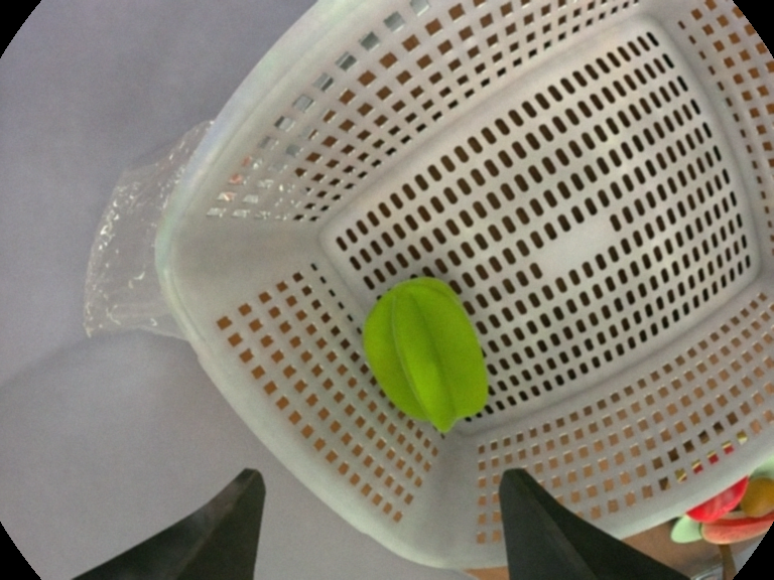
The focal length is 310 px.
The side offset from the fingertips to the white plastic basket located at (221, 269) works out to 8.6 cm left.
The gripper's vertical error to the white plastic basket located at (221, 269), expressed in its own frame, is 8.3 cm up.
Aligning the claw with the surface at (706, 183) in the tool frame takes 20.4 cm right and 14.0 cm up.
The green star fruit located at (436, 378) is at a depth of 15.6 cm.
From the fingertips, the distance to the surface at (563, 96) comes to 20.8 cm.
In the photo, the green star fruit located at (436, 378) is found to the right of the gripper.
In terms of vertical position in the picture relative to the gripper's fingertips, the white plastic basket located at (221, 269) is further up.
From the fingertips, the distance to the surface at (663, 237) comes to 20.1 cm.
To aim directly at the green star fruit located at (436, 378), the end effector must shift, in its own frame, up.
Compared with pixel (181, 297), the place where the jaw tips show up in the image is lower.
